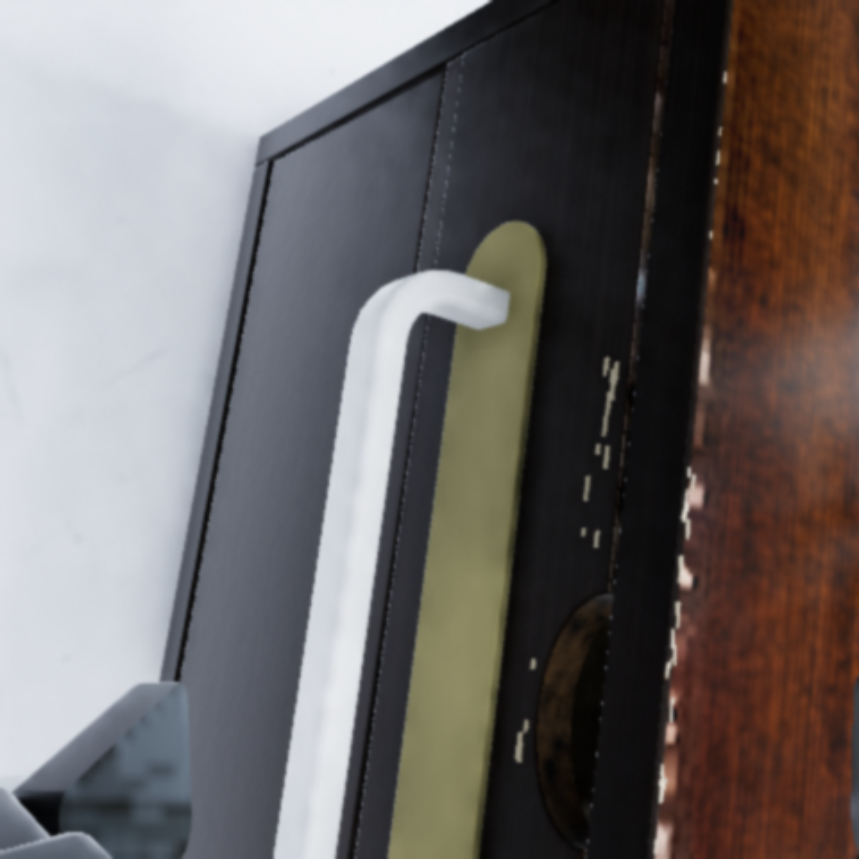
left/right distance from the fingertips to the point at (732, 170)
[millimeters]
About 37 mm right.
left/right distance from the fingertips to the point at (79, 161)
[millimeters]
About 138 mm left.
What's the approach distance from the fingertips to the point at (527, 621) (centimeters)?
That'd be 7.0 cm.
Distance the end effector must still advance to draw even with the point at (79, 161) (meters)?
Looks like 0.199 m.
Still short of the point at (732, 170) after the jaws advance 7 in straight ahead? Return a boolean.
false
